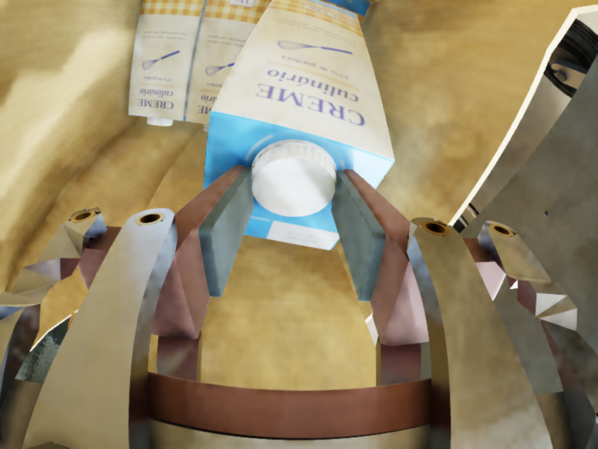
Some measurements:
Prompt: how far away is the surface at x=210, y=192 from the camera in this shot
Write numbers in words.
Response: seven centimetres

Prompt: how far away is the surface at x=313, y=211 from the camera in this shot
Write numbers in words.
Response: eleven centimetres

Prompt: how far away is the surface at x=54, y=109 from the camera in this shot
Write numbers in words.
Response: eleven centimetres

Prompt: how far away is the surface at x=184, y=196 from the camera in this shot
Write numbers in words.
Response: twenty centimetres

